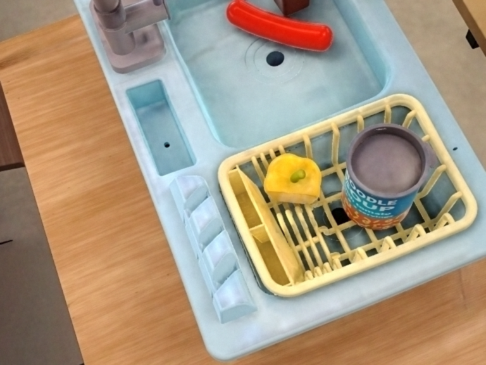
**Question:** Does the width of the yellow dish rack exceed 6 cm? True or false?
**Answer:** True

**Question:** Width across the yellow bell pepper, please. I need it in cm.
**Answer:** 4.5

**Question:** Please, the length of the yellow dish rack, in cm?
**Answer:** 18.6

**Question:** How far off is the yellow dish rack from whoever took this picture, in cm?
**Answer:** 60.9

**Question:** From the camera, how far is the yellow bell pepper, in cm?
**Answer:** 56.8

